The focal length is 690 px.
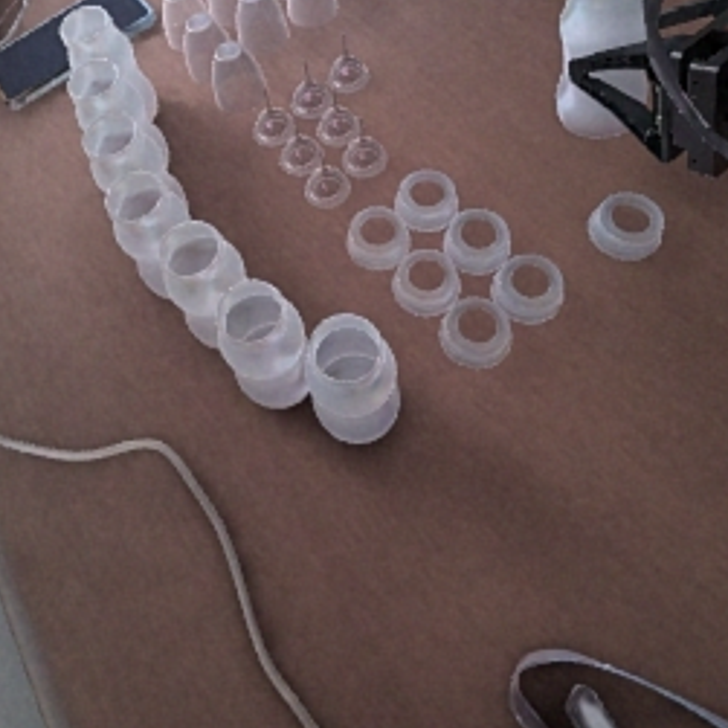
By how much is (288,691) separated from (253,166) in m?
0.345

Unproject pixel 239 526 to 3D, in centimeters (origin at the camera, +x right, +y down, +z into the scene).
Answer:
(-7.8, 9.4, 43.3)

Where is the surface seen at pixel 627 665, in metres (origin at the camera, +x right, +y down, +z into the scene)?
(0.127, 0.145, 0.407)

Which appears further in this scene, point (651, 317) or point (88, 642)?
point (651, 317)

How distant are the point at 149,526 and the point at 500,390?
0.759ft

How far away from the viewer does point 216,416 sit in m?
0.454

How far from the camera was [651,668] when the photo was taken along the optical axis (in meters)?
0.407

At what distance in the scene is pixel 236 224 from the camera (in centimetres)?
50.0

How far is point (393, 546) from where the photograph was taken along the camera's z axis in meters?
0.427

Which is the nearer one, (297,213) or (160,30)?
(297,213)

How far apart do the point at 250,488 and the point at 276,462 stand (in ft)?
0.073

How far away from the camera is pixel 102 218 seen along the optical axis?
1.663ft

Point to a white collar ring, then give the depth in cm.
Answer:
(381, 253), 46.7 cm

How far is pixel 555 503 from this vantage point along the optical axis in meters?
0.432

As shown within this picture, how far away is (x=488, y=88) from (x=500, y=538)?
326mm

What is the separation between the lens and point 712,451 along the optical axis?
43.9 centimetres

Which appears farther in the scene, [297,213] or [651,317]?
[297,213]

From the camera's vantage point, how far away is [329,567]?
1.393ft
